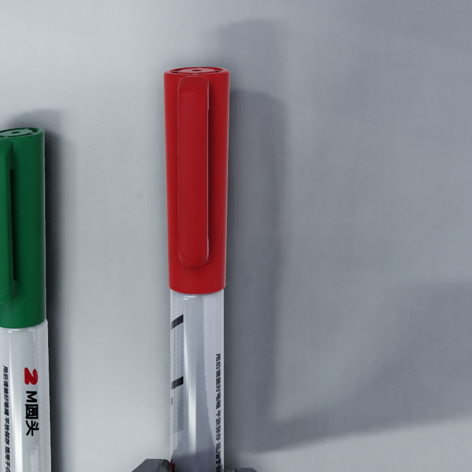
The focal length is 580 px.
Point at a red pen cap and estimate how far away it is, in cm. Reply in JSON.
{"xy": [194, 265], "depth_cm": 10.2}
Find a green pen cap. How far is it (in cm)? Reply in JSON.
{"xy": [5, 201], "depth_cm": 11.3}
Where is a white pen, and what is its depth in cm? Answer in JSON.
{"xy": [187, 333], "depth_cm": 10.6}
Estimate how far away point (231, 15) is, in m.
0.123
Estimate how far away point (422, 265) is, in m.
0.126
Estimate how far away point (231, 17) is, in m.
0.123
